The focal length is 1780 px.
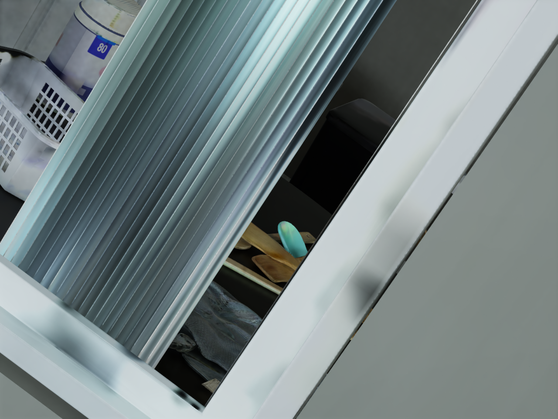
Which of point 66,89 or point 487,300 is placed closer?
point 487,300

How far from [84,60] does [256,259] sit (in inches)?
17.11

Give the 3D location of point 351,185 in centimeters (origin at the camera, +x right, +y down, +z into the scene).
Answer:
(18.6, -6.2, 456.5)

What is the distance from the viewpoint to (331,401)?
1811 mm

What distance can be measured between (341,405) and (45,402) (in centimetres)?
32.9

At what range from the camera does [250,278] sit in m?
2.818

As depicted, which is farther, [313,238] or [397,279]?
[313,238]

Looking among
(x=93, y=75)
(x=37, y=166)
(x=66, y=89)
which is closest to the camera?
(x=37, y=166)

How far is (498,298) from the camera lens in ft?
5.718

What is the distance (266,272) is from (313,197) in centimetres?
175.1

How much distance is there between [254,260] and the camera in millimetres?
2877

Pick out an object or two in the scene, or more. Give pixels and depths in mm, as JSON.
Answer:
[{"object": "wooden spatula", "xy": [249, 234], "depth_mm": 2931}]

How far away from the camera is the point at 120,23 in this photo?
2.908 meters

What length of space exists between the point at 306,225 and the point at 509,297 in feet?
4.794

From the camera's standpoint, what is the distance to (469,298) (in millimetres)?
1751

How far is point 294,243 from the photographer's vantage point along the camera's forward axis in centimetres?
302.0

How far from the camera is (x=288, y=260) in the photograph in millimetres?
2932

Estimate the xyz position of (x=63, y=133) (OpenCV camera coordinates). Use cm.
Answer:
(-33.1, -11.6, 274.3)
